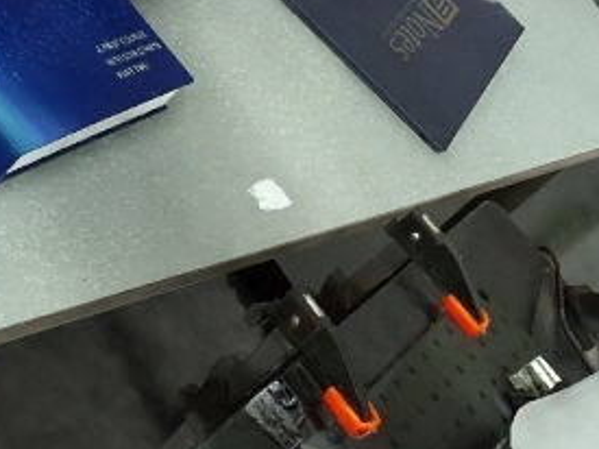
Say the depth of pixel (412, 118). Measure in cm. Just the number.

150

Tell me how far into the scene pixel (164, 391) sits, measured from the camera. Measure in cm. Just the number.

229

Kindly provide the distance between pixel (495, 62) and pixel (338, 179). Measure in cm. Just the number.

32

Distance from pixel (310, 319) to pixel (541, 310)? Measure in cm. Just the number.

34

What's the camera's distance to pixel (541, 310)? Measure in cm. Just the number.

143

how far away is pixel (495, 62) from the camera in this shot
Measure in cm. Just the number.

163

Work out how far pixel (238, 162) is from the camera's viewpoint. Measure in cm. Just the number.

129

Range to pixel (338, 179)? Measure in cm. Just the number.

137

